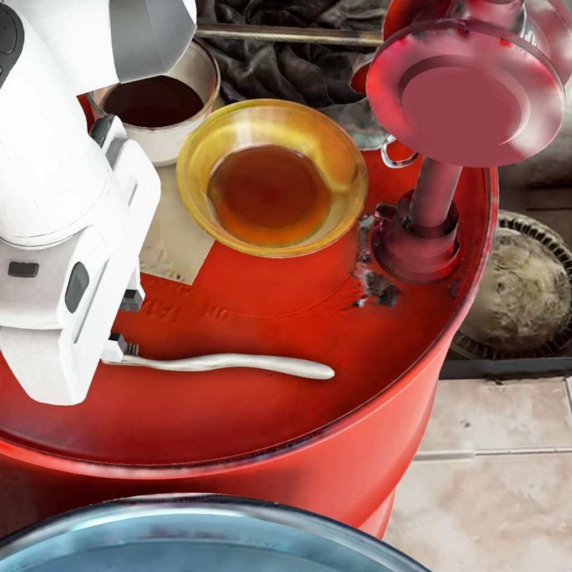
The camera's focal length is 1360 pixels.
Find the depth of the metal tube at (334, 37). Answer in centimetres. About 118.7cm
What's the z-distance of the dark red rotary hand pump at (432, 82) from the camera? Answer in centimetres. About 89.6cm
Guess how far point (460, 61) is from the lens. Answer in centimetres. About 87.8cm
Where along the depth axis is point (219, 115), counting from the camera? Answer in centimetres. About 112.2cm
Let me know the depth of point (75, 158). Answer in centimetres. About 84.7cm
